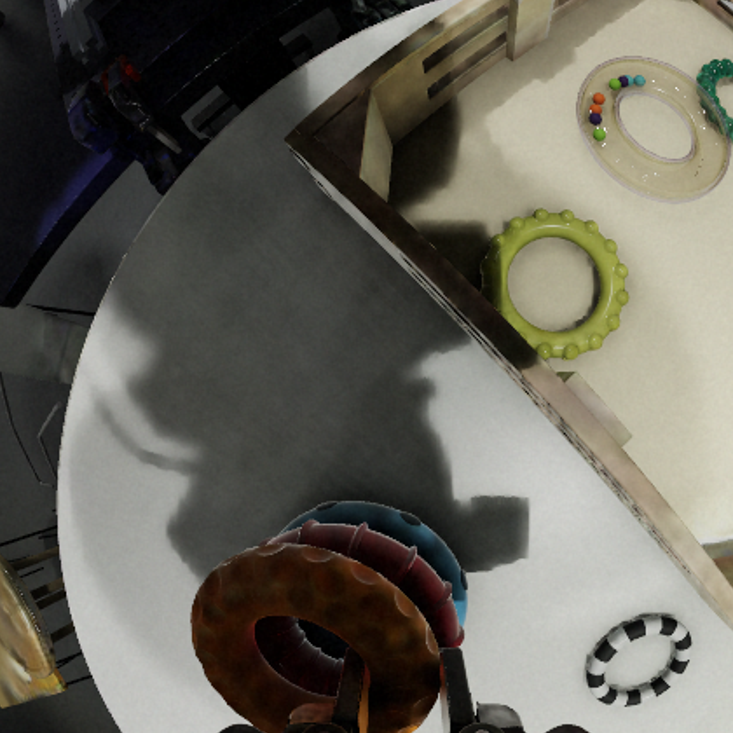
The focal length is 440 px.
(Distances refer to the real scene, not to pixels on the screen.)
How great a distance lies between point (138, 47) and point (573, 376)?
40.6cm

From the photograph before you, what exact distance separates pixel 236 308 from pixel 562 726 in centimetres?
21.8

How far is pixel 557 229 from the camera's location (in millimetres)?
170

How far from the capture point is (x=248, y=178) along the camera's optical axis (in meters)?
0.218

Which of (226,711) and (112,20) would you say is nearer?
(226,711)

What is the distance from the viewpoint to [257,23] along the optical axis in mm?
252

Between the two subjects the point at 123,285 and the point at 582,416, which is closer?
the point at 582,416

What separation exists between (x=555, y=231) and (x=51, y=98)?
1.612ft

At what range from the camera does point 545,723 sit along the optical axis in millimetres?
175

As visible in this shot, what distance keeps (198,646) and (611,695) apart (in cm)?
20.4

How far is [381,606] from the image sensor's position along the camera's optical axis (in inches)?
4.42

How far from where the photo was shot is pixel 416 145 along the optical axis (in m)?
0.195

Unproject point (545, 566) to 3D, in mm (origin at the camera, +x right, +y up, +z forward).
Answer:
(82, -95, 180)

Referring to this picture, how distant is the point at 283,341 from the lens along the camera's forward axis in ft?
0.692

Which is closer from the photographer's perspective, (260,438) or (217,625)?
(217,625)

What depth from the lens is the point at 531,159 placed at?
182mm

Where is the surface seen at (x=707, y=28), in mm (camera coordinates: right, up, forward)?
(207, 213, 154)
